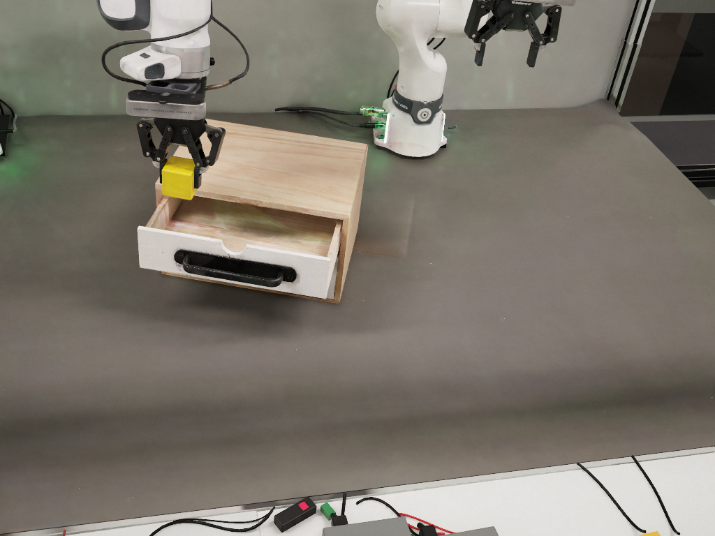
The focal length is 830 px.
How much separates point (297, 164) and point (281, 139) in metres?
0.10

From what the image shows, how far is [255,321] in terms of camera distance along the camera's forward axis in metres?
1.51

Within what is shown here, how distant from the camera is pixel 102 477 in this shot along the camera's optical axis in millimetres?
1204

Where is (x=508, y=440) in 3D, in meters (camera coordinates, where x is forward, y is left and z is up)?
(1.342, -0.244, -0.278)

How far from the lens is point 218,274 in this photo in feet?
4.45

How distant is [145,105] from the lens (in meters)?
1.22

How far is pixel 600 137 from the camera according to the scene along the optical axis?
2.24m

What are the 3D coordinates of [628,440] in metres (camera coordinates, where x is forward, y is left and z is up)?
(1.367, -0.445, -0.284)

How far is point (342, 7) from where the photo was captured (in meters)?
2.03

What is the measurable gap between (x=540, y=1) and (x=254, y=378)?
74.6 centimetres

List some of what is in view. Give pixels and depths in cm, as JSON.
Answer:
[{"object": "wooden cabinet", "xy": [269, 225], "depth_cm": 153.9}, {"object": "yellow block", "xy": [178, 169], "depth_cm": 134.0}]

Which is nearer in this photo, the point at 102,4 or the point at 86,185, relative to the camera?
the point at 102,4

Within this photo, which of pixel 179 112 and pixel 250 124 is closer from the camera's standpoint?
pixel 179 112

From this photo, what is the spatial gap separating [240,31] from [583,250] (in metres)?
0.96

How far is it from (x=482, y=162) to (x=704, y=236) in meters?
0.54

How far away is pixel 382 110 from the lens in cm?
207.1

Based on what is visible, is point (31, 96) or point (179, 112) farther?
point (31, 96)

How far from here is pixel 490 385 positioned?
4.714 ft
